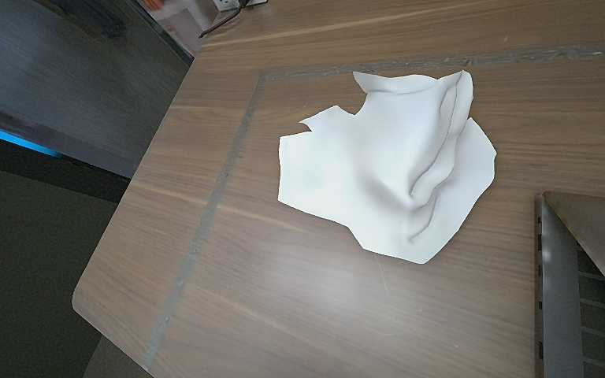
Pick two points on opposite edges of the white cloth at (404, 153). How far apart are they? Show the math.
Physical size: about 19.0 cm
Edge pixels: (325, 109), (479, 196)
Size in the image = sqrt((479 - 325)^2 + (196 - 109)^2) = 177 px
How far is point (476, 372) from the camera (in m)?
0.161
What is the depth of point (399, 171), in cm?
16.5
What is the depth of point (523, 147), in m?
0.201
